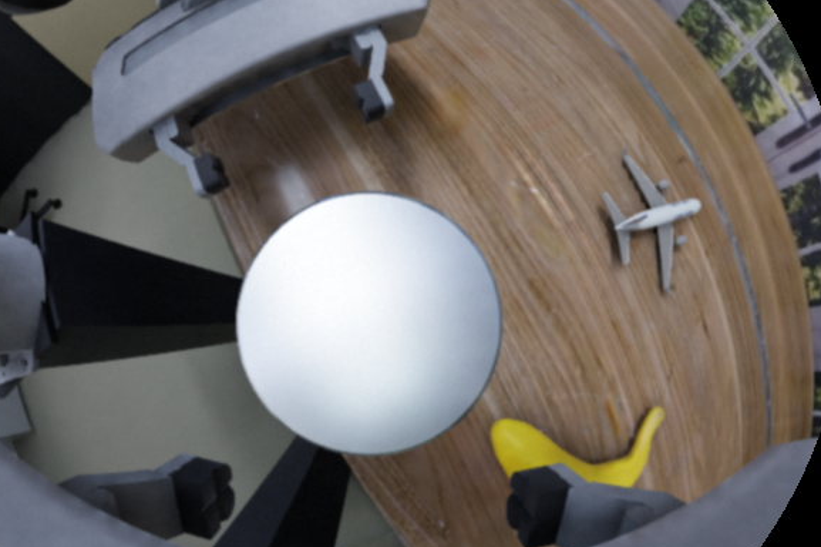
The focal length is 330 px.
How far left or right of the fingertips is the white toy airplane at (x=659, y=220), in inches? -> right: 9.5
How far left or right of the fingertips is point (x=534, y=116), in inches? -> right: 5.4
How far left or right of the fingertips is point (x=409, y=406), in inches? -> right: 0.4
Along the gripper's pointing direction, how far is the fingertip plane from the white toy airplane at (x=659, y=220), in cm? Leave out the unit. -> 12.1
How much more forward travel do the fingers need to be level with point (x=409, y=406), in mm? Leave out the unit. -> 14
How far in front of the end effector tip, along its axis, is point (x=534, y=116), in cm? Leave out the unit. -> 14.3
